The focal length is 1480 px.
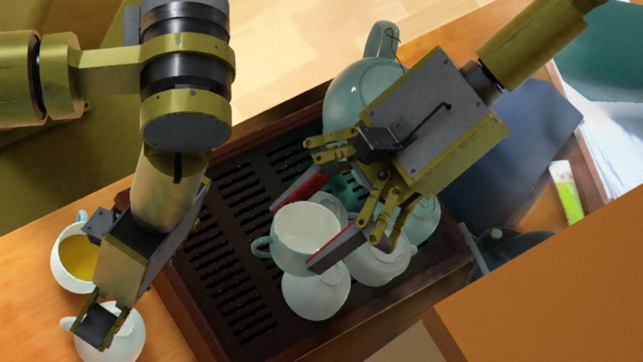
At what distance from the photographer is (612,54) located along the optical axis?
1.71 meters

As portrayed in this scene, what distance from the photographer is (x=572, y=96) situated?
5.669ft

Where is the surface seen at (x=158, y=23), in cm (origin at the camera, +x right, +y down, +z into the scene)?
(-11.1, -10.8, 101.4)

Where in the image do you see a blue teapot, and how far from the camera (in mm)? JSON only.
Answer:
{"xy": [343, 102], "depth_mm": 1451}

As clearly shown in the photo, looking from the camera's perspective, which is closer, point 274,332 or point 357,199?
point 274,332

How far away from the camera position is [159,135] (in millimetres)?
1005

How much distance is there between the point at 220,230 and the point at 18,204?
58.0 cm

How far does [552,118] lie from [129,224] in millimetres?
708

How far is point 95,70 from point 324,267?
0.36m

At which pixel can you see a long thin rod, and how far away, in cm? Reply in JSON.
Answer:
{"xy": [475, 252], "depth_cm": 154.4}

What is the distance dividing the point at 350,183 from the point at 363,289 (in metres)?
0.12

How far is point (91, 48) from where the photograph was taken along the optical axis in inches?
73.36

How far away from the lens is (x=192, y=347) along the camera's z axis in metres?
1.42

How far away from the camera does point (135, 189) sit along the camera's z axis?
1088 mm

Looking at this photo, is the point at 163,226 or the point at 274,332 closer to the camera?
the point at 163,226

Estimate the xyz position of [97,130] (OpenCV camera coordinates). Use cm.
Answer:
(-30.7, -6.9, 203.0)

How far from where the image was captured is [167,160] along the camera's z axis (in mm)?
1036

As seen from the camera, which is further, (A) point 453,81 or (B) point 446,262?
(B) point 446,262

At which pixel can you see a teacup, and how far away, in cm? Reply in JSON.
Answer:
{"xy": [301, 220], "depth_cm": 134.8}

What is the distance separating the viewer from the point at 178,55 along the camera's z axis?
39.16 inches
